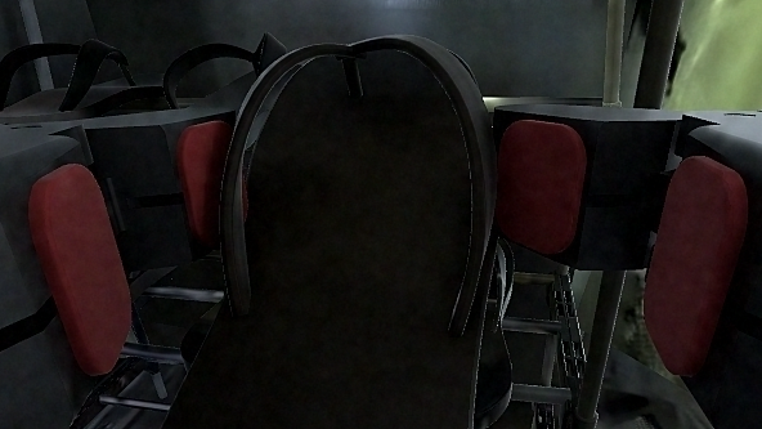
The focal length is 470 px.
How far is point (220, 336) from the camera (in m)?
0.130
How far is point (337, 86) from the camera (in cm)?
20.9
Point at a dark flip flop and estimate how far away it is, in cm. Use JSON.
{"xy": [366, 217], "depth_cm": 16.0}
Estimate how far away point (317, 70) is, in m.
0.218
